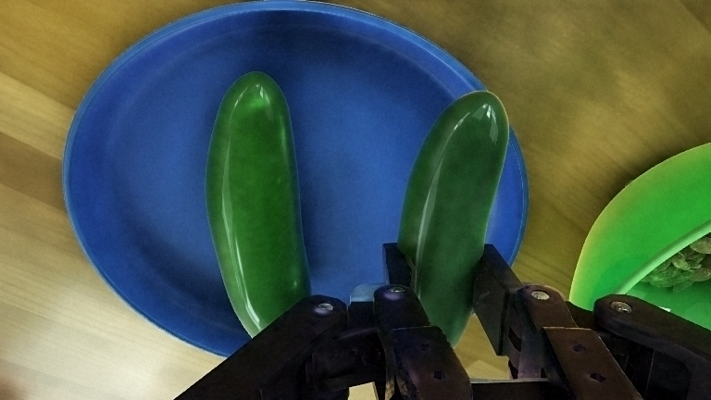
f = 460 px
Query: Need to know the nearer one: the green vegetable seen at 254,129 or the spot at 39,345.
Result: the green vegetable seen at 254,129
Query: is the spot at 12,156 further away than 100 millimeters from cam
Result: yes
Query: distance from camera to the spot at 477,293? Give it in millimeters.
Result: 151 millimeters
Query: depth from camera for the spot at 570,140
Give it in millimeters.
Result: 191 millimeters
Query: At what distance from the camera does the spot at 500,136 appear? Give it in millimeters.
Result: 124 millimeters
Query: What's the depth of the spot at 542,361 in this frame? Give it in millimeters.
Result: 98 millimeters
